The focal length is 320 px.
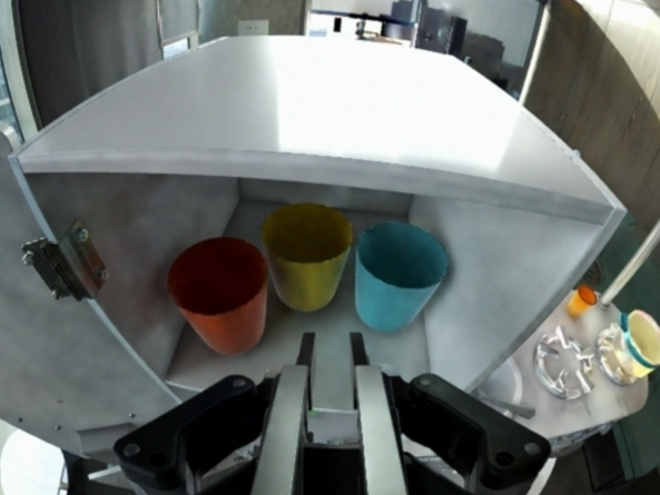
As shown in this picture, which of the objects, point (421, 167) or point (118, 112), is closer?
point (421, 167)

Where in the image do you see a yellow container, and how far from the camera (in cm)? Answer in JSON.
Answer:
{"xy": [632, 346], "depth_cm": 35.5}

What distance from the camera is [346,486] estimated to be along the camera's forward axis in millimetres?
66

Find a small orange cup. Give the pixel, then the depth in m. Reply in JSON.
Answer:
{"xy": [583, 290], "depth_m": 0.492}

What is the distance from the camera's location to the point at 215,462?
92 millimetres

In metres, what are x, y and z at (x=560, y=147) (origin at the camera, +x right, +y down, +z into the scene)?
(0.108, -0.046, 0.116)

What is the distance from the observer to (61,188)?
0.381 feet

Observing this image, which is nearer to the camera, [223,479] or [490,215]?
[223,479]

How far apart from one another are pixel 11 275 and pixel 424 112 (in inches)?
9.33

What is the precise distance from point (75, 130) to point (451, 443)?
7.43 inches

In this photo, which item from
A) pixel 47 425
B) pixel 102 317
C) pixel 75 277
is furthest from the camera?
pixel 47 425

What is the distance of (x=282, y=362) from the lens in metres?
0.266

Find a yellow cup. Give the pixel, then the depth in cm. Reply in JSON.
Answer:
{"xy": [315, 245], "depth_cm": 32.4}

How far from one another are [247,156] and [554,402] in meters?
0.554

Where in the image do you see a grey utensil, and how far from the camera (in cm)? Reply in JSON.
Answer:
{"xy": [528, 415], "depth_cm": 34.6}

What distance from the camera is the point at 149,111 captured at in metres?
0.106

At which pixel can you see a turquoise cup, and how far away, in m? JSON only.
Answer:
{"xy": [404, 250], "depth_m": 0.300}

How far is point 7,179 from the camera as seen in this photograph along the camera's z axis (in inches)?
3.58

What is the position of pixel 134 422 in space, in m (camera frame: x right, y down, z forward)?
(-0.235, 0.210, 0.290)

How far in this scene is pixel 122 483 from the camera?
1.228 feet

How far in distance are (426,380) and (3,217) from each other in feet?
0.690

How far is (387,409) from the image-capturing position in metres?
0.085
